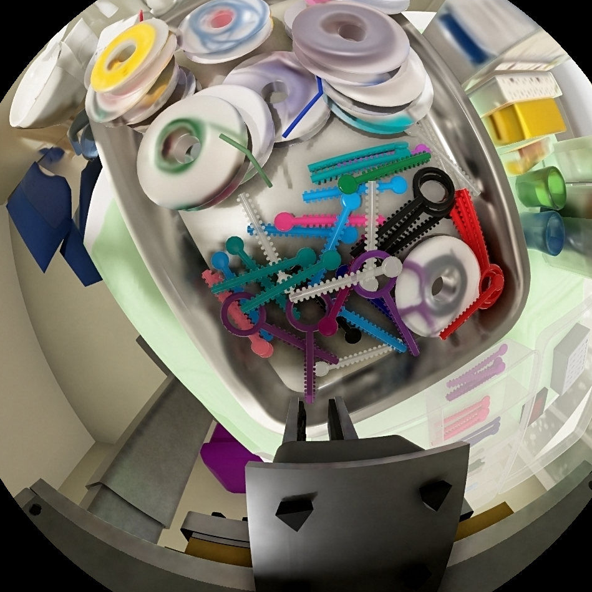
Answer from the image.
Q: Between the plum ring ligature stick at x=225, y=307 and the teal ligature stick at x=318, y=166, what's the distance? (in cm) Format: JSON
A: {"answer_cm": 9.3}
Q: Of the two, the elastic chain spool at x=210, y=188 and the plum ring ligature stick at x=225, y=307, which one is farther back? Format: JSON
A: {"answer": "plum ring ligature stick"}
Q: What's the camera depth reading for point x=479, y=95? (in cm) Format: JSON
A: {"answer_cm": 8.4}
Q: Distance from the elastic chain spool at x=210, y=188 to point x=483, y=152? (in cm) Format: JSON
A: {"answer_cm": 14.8}
